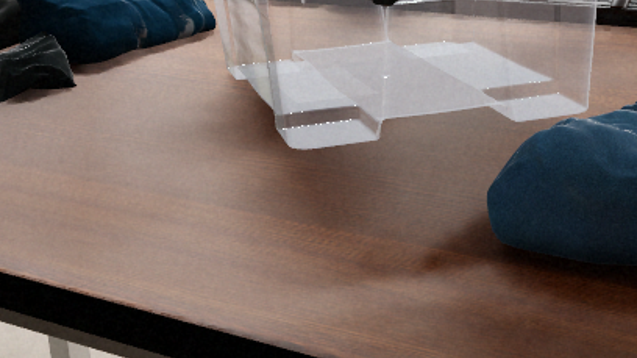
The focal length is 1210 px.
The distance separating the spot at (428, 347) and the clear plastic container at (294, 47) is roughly 0.298 meters.
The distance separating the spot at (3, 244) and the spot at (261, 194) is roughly 0.180 meters.
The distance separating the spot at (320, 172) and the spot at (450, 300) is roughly 0.240 meters.
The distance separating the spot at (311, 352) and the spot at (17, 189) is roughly 0.360 meters.
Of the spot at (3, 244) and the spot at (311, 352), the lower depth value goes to the spot at (311, 352).
